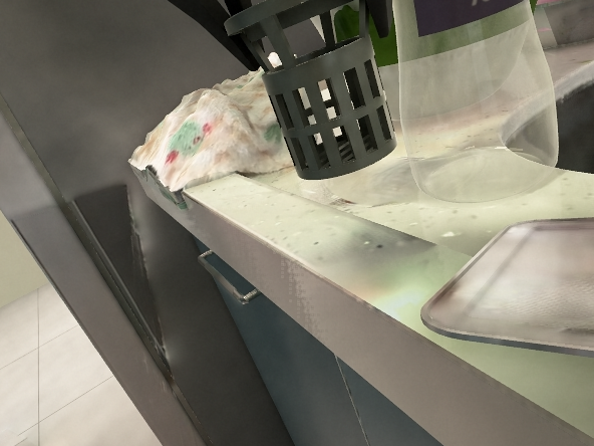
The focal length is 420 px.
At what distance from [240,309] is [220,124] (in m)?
0.33

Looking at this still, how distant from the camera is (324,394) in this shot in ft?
1.44

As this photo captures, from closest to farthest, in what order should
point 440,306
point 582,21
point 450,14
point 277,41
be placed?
point 440,306 → point 277,41 → point 450,14 → point 582,21

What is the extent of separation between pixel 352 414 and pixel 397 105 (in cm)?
28.1

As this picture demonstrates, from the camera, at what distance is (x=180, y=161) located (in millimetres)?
391

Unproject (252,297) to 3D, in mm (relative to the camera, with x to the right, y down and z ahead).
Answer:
(-46, 76, 426)

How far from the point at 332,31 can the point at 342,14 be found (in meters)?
0.17

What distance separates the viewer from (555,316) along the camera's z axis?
11.1 centimetres

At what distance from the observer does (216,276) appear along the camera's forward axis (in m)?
0.48

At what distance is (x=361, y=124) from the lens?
0.651ft

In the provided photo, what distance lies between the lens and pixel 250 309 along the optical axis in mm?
555

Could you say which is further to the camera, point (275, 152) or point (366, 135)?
point (275, 152)

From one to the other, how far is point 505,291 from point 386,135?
0.250 feet

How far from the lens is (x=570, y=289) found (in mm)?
126

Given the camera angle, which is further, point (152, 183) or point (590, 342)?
point (152, 183)

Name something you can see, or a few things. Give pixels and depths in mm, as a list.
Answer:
- shallow rectangular metal tray (543, 295): 124 mm
- grey sink strainer basket (375, 117): 164 mm
- clear plastic bottle (482, 109): 206 mm

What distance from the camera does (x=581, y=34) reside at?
1.448 feet

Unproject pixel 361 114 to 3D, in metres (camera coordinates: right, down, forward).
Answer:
(0.024, -0.041, 0.160)
